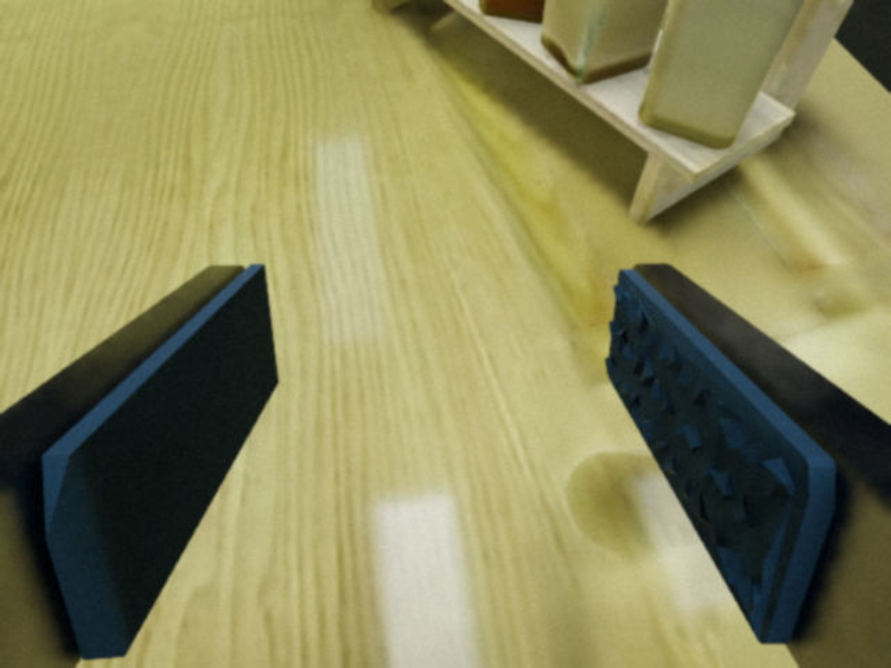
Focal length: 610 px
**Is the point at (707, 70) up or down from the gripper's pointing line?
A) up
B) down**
A

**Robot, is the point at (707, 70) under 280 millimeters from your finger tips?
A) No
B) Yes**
B

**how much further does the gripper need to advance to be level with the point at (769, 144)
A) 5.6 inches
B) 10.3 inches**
B

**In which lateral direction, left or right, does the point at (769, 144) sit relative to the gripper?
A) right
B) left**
A

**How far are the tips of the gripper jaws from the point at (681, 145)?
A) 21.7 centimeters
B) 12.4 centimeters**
A

